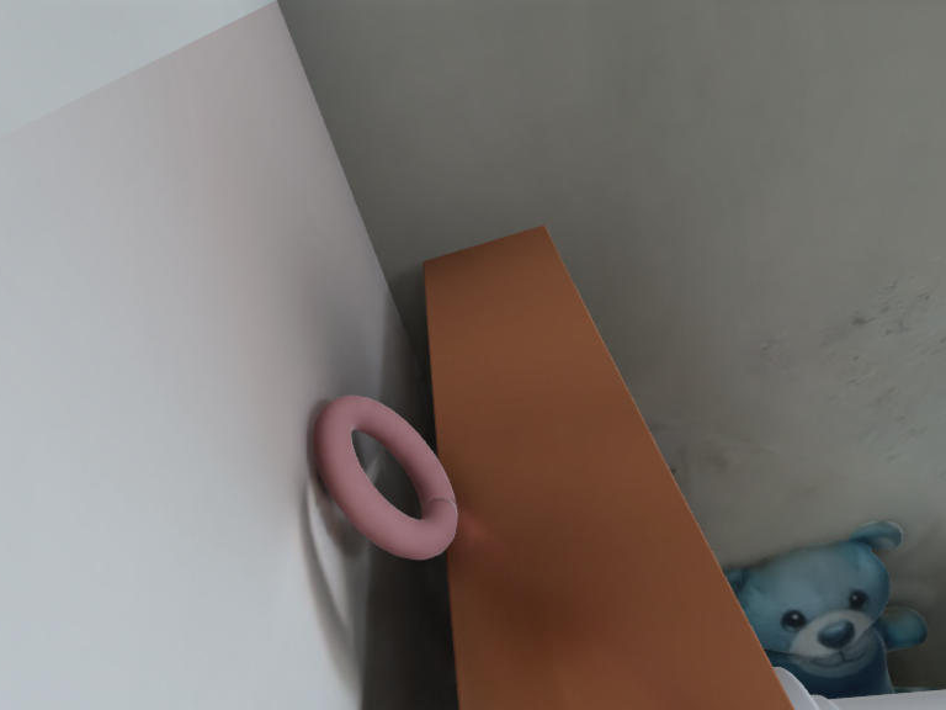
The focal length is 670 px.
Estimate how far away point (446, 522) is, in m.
0.215
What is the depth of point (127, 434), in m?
0.119
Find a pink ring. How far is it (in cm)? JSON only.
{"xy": [350, 485], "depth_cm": 19.4}
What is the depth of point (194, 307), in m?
0.158
